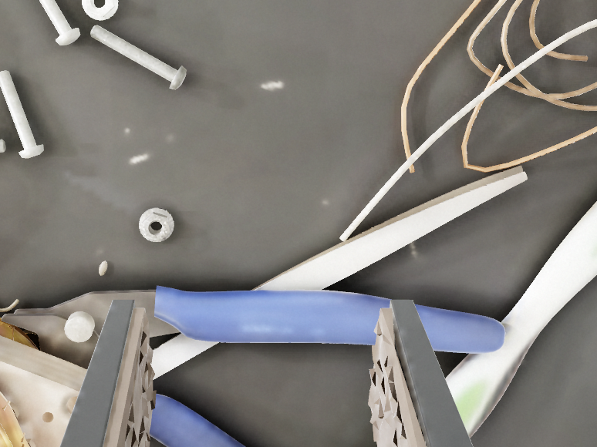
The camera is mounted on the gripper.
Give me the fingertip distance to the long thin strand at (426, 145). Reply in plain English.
Something like 0.085 meters.

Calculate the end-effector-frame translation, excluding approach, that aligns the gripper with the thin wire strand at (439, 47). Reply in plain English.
Move 0.049 meters to the right and 0.034 meters up.

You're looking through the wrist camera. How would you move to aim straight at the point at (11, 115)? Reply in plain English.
0.064 meters to the left and 0.021 meters up in the gripper's own frame.

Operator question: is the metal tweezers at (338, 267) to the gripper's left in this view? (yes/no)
no

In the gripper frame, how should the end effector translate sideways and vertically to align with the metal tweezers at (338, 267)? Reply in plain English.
In the end effector's frame, pointing the fingers straight at the metal tweezers at (338, 267) calls for a shift of 0.023 meters to the right and 0.022 meters down.

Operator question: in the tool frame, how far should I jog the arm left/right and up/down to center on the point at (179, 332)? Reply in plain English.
To center the point at (179, 332) on the tool axis, the gripper moves 0.022 meters to the left and 0.040 meters down.

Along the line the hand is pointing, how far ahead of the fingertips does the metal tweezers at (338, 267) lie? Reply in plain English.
Close to 0.060 meters.

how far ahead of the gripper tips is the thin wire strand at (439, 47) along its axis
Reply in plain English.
0.084 meters from the fingertips.

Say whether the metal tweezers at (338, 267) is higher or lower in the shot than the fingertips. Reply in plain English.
In the shot, the metal tweezers at (338, 267) appears higher than the fingertips.

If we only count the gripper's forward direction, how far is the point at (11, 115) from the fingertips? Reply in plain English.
That'd be 0.068 meters.

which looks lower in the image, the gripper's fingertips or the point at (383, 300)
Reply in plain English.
In the image, the gripper's fingertips appear lower than the point at (383, 300).

